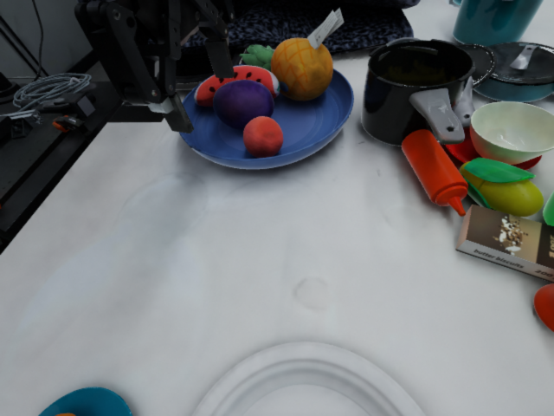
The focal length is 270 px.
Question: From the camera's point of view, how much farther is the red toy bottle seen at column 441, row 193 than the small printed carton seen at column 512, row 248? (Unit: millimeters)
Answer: Approximately 35 mm.

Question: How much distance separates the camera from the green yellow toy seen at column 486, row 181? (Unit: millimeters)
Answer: Roughly 256 mm from the viewpoint.

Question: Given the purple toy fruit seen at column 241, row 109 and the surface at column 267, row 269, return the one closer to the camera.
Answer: The surface at column 267, row 269 is closer to the camera.

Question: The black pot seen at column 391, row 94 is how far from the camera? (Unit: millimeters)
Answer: It's 291 mm away.

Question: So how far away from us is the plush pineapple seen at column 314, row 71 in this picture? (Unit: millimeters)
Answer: 357 mm from the camera.

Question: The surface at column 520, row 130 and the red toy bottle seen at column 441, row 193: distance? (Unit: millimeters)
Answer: Roughly 148 mm in a straight line.

